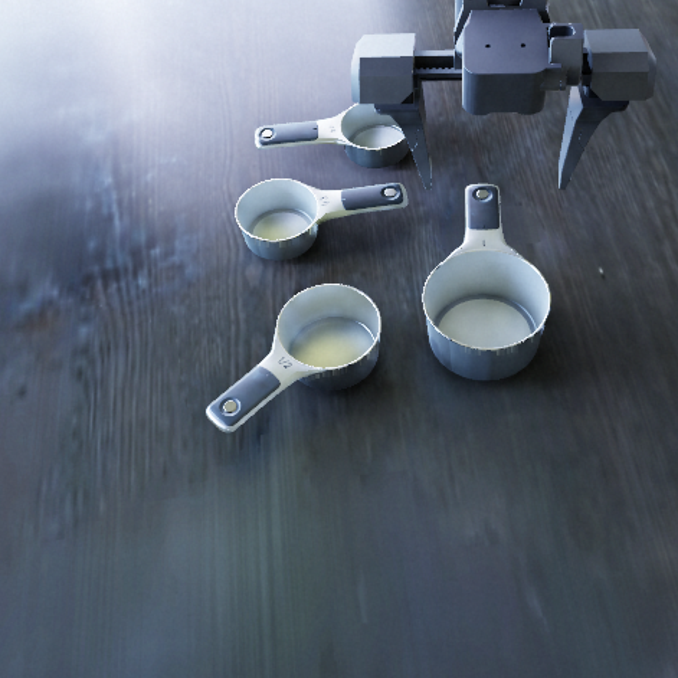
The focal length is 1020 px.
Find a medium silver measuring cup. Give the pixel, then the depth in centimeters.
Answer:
[324, 328], 74.2 centimeters

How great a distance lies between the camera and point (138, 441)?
0.700m

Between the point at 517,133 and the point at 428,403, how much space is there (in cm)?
27.7

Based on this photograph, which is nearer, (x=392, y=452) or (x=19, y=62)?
(x=392, y=452)

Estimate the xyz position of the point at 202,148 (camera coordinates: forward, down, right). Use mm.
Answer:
(865, -162, -117)

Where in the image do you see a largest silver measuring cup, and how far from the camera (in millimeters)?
(501, 326), 732 millimeters

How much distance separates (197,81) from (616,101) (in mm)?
423

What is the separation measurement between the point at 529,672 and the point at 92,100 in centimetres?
61.8

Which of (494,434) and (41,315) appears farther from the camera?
(41,315)

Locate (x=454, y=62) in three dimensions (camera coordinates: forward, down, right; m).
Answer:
(0.619, -0.169, 0.070)

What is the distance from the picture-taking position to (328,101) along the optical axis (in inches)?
34.98

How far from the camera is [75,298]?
0.779m

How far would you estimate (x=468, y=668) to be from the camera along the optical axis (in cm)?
59.3

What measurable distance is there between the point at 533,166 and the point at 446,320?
172 millimetres

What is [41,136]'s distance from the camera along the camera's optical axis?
890 millimetres

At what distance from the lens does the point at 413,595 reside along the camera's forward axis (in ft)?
2.038

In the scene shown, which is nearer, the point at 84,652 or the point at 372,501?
the point at 84,652

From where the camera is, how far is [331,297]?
28.82 inches

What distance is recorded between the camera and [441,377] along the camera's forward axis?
71.2 centimetres
